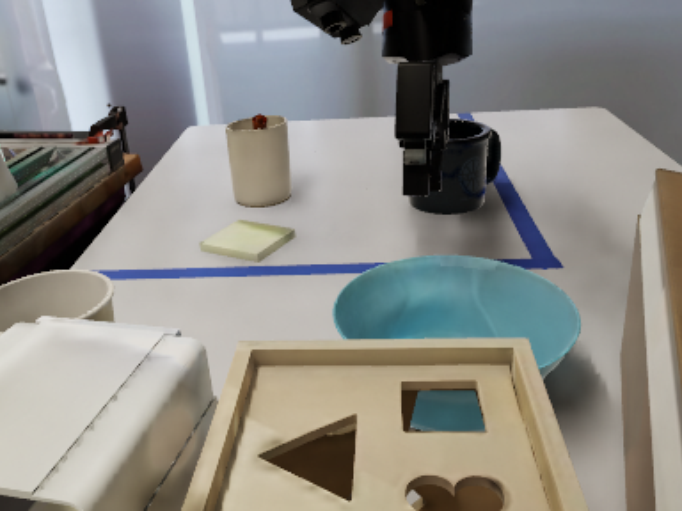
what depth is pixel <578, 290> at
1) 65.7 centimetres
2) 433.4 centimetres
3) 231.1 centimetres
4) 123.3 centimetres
1
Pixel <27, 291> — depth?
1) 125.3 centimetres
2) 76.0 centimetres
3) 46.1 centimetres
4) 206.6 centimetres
3
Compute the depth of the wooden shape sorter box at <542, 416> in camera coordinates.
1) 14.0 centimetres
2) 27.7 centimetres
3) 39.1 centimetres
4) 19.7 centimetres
2
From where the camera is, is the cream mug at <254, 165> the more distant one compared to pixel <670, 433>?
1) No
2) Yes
2
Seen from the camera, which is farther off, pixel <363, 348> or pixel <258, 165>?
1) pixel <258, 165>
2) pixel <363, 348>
1
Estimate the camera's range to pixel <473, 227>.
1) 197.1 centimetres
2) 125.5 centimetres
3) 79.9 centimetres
3
